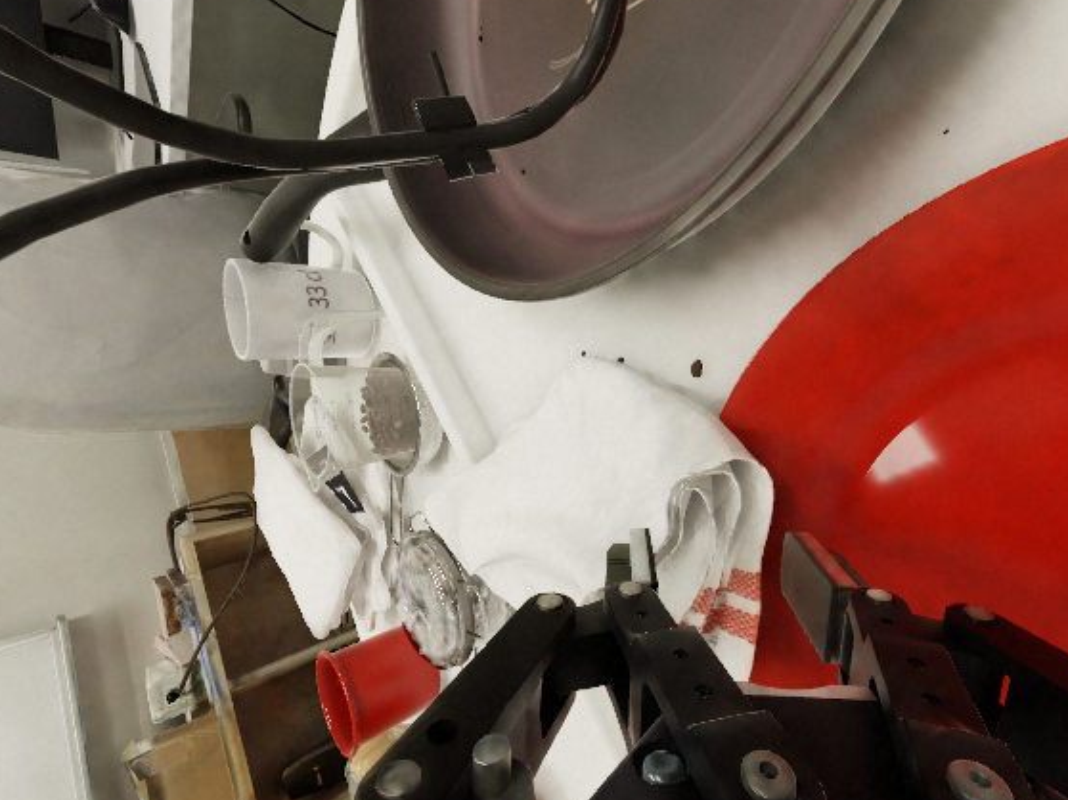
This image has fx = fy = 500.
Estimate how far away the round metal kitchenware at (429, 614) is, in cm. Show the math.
Actual size ~ 9.6 cm
Edge pixels: (409, 536), (443, 669)
Size in the image = sqrt((443 - 409)**2 + (669 - 536)**2) = 137 px
Depth = focal length * actual size / size in the image = 500 * 9.6 / 137 = 35.0 cm
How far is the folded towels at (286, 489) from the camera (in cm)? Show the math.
Actual size ~ 19.1 cm
Edge pixels: (255, 426), (344, 605)
Size in the image = sqrt((344 - 255)**2 + (605 - 426)**2) = 200 px
Depth = focal length * actual size / size in the image = 500 * 19.1 / 200 = 47.8 cm
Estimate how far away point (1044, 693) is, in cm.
9.2
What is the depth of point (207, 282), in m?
1.134
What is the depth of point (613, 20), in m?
0.098
